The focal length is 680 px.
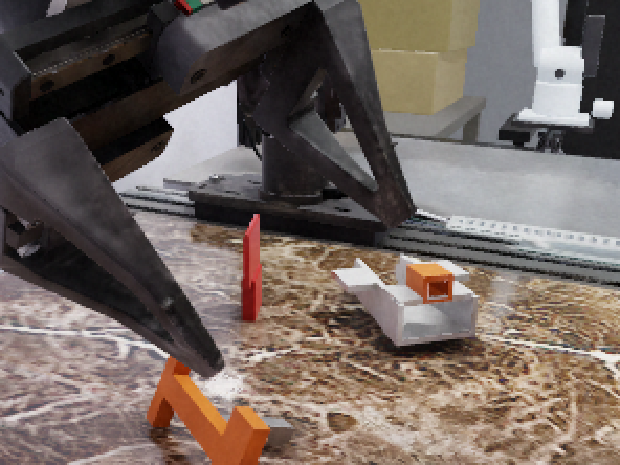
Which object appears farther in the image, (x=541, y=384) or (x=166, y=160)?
(x=166, y=160)

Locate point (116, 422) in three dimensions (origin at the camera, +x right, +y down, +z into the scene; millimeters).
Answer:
(-94, 93, 334)

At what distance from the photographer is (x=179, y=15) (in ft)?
0.658

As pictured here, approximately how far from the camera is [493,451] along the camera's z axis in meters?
0.317

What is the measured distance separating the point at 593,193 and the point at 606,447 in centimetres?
48.9

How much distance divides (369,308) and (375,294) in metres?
0.019

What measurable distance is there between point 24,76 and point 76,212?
1.49 inches

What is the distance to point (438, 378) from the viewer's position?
0.379 meters

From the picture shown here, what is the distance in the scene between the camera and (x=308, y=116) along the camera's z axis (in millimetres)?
272

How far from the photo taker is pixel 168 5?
0.201 metres

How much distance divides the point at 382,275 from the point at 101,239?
0.366 meters

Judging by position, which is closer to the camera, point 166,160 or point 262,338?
point 262,338

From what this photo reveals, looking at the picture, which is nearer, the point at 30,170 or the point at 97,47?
the point at 30,170

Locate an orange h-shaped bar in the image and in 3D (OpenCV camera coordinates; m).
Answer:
(235, 447), at (-0.029, 0.085, 0.270)

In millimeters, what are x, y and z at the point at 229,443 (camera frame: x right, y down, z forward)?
(-32, 85, 274)

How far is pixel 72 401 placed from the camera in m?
0.350

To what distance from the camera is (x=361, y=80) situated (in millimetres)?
231

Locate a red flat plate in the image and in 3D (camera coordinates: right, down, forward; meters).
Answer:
[252, 288], at (-0.036, 0.035, 0.431)

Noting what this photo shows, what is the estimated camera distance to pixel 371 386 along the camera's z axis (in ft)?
1.212
